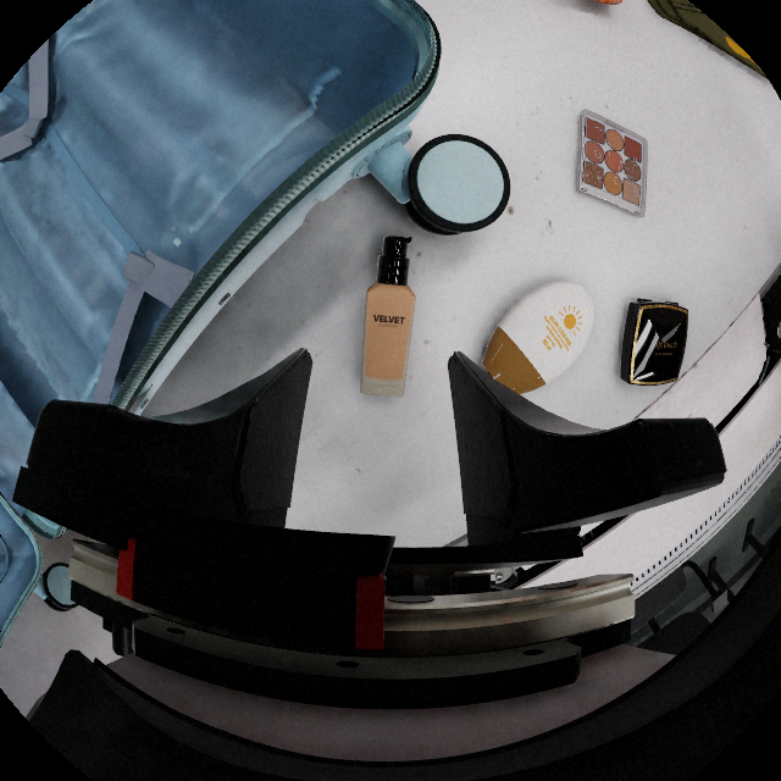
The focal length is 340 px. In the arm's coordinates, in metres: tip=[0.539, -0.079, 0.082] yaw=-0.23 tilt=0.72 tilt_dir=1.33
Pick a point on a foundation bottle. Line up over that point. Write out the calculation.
Foundation bottle: at (398, 311)
Spot straight below the gripper: (379, 326)
Offset right in the picture ≈ 0.010 m
Offset up in the picture ≈ 0.009 m
Picture right, in the arm's axes = (cos(yaw), sin(yaw)) = (cos(-0.23), sin(-0.23)) = (0.974, -0.228)
Picture up, in the arm's axes = (-sin(yaw), cos(yaw)) = (0.228, 0.974)
Move = offset right · picture right + offset up · picture up = 0.010 · (0.974, -0.228) + 0.009 · (0.228, 0.974) = (0.012, 0.006) m
Target = tip + move = (0.539, -0.079) + (0.012, 0.006) = (0.551, -0.073) m
Length of the move = √(0.012² + 0.006²) = 0.013 m
Lined up before moving (within 0.02 m)? 0.013 < 0.02, so yes
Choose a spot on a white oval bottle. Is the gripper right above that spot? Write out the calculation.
White oval bottle: at (561, 311)
Spot straight below the gripper: (379, 326)
Offset right in the picture ≈ 0.116 m
Offset up in the picture ≈ 0.016 m
Picture right, in the arm's axes = (cos(yaw), sin(yaw)) = (cos(-0.23), sin(-0.23)) = (0.974, -0.228)
Picture up, in the arm's axes = (-sin(yaw), cos(yaw)) = (0.228, 0.974)
Move = offset right · picture right + offset up · picture up = 0.116 · (0.974, -0.228) + 0.016 · (0.228, 0.974) = (0.117, -0.011) m
Target = tip + move = (0.539, -0.079) + (0.117, -0.011) = (0.656, -0.090) m
Length of the move = √(0.117² + (-0.011)²) = 0.118 m
Lined up (within 0.02 m)? 0.118 ≥ 0.02, so no
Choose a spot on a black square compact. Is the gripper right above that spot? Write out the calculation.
Black square compact: at (648, 355)
Spot straight below the gripper: (379, 326)
Offset right in the picture ≈ 0.209 m
Offset up in the picture ≈ -0.008 m
Picture right, in the arm's axes = (cos(yaw), sin(yaw)) = (cos(-0.23), sin(-0.23)) = (0.974, -0.228)
Picture up, in the arm's axes = (-sin(yaw), cos(yaw)) = (0.228, 0.974)
Move = offset right · picture right + offset up · picture up = 0.209 · (0.974, -0.228) + (-0.008) · (0.228, 0.974) = (0.202, -0.055) m
Target = tip + move = (0.539, -0.079) + (0.202, -0.055) = (0.741, -0.134) m
Length of the move = √(0.202² + (-0.055)²) = 0.209 m
Lined up (within 0.02 m)? 0.209 ≥ 0.02, so no
